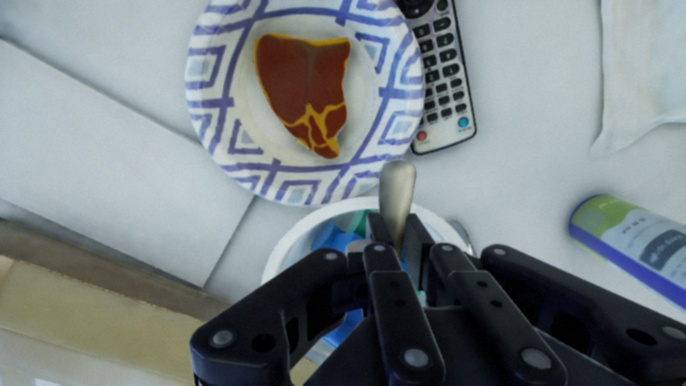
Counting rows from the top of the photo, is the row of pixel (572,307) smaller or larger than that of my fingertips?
larger
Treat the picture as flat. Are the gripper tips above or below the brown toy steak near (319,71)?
below
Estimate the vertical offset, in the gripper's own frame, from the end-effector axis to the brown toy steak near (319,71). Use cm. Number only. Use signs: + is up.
7.8
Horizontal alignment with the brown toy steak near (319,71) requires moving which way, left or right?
left
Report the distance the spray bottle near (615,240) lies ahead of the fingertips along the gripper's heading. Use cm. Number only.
5.7
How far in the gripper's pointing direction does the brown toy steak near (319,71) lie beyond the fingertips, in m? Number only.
0.084
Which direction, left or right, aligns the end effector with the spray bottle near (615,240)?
right
